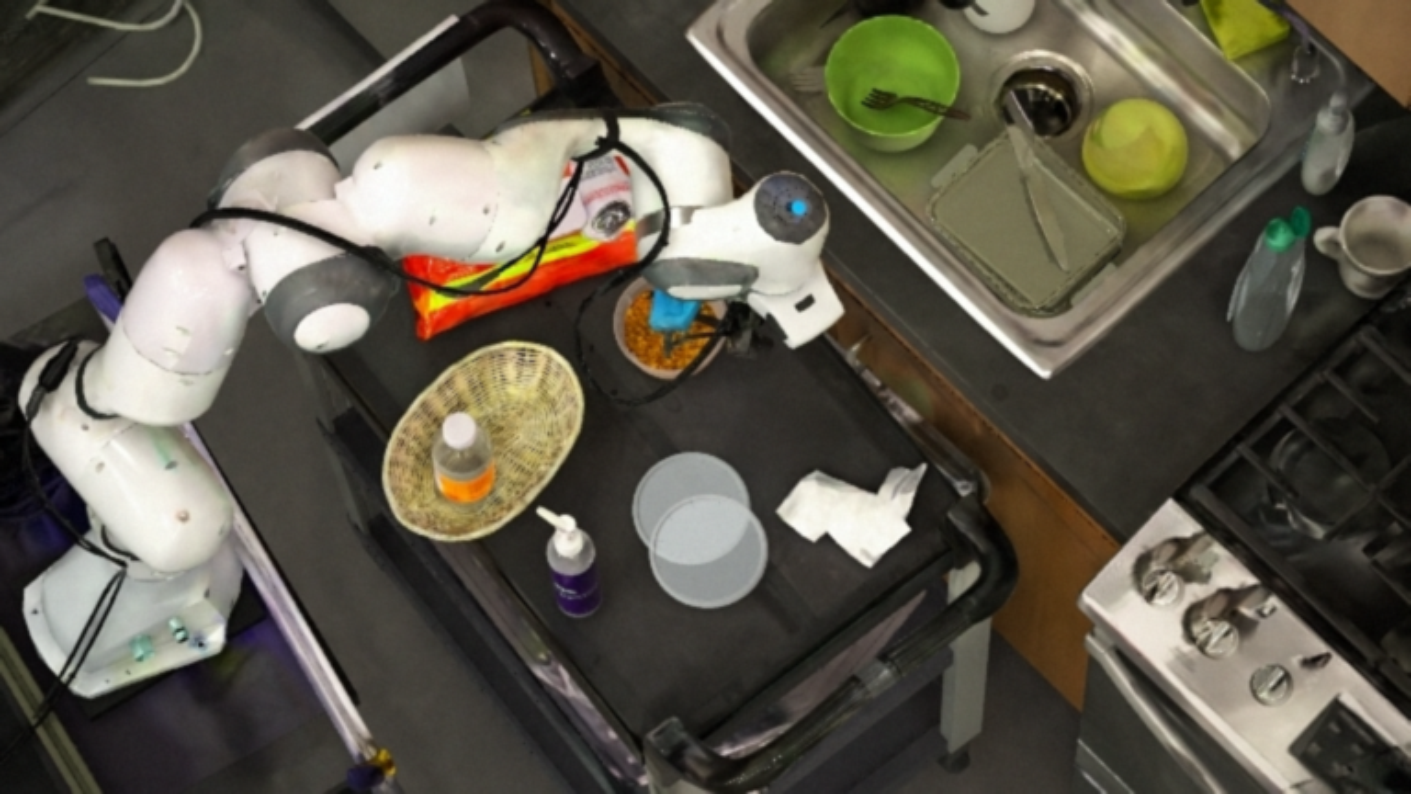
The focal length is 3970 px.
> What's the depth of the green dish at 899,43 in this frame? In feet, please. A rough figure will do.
14
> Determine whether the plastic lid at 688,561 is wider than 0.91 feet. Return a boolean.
false
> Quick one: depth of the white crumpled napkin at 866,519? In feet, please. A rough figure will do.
13
